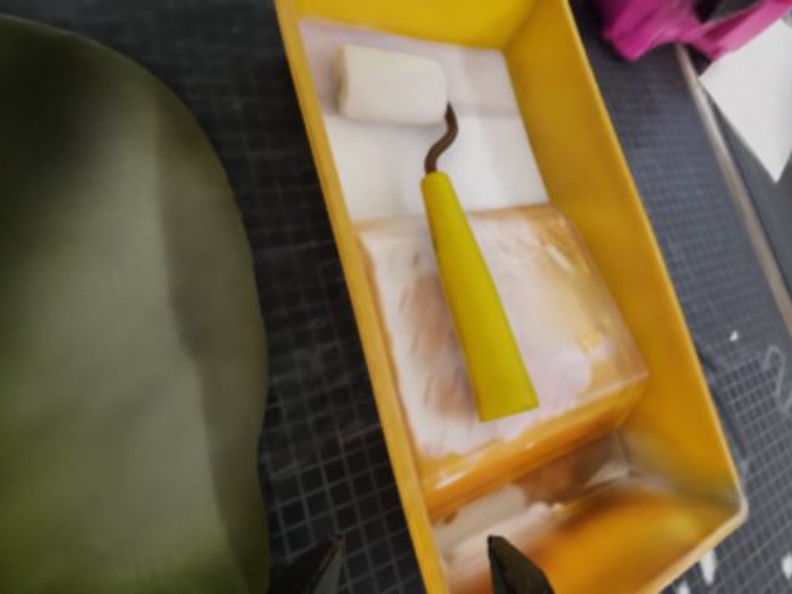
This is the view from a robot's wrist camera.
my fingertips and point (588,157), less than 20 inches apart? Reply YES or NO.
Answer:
YES
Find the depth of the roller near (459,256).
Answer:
That's 6.6 inches.
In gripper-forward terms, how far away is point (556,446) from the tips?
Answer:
About 3.7 inches along the axis.
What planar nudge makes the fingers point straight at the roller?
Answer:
0.6 inches to the right and 2.4 inches up.
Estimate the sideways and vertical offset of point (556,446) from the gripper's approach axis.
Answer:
You'd move 2.6 inches to the right and 1.4 inches down.
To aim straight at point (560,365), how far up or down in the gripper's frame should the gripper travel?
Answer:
Jog 0.3 inches up.
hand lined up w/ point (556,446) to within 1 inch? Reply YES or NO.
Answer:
NO
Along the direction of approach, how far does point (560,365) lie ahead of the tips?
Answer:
Estimated 3.8 inches.
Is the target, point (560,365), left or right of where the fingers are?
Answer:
Should be right.
